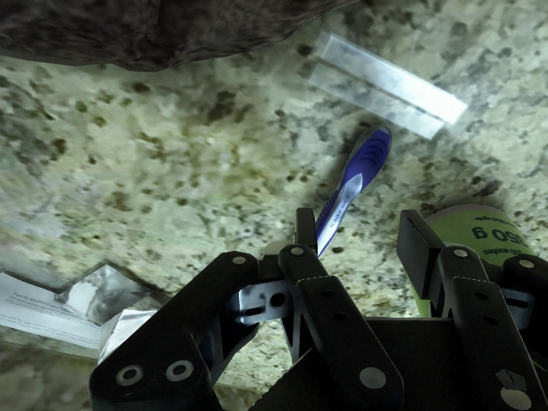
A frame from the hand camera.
> point (118, 222) or point (478, 137) nearer to camera
Answer in a sentence.
Out of point (118, 222) and point (478, 137), closest to the camera is point (478, 137).
> the razor seen at (380, 138) or point (277, 221) nearer to camera
Answer in a sentence.
Out of the razor seen at (380, 138) and point (277, 221), closest to the camera is the razor seen at (380, 138).
> point (466, 2) or point (56, 130) nearer to camera
Answer in a sentence.
Out of point (466, 2) and point (56, 130), closest to the camera is point (466, 2).
> If I drew a straight line from point (118, 222) to the razor seen at (380, 138), how long would it be? Report lengths in m. Answer in a sentence.
In the real scene, point (118, 222) and the razor seen at (380, 138) are separated by 0.153 meters, point to point.
